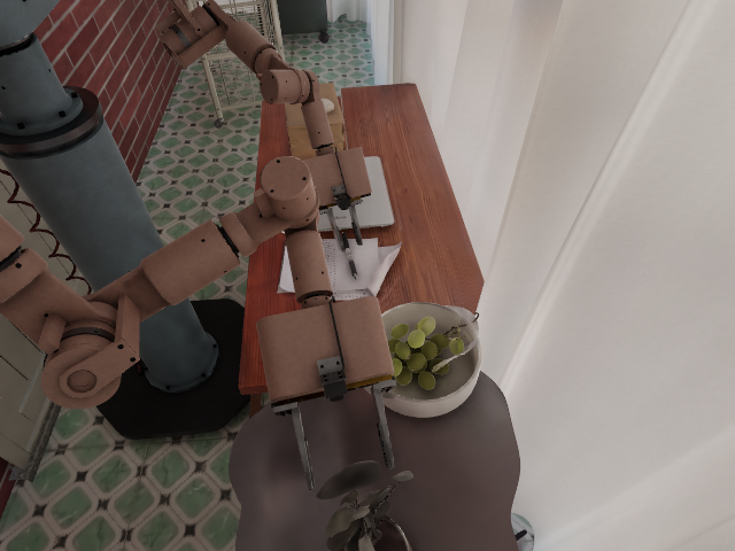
Euclidean the potted plant at (356, 526)–pixel (647, 435): 14.6 inches
deeper object, the green grapes at (410, 358) vs the potted plant at (356, 526): the green grapes
measured depth of pixel (25, 541): 44.1 inches
measured depth of pixel (647, 435): 22.2 inches
pixel (90, 402) depth estimate: 17.9 inches
pixel (389, 125) z distance from camera: 54.8 inches
measured distance the green grapes at (410, 358) to pixel (90, 402): 15.0 inches
